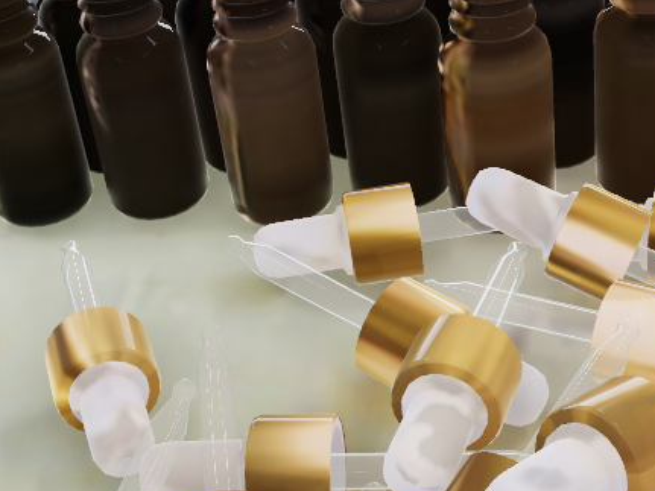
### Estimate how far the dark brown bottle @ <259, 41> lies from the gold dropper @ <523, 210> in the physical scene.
Approximately 0.069 m.

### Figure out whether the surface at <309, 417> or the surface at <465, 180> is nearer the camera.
The surface at <309, 417>.

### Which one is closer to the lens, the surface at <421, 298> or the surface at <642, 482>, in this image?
The surface at <642, 482>.

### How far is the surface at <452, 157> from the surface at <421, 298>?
Approximately 0.053 m.

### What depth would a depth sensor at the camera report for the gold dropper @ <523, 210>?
Approximately 0.274 m.

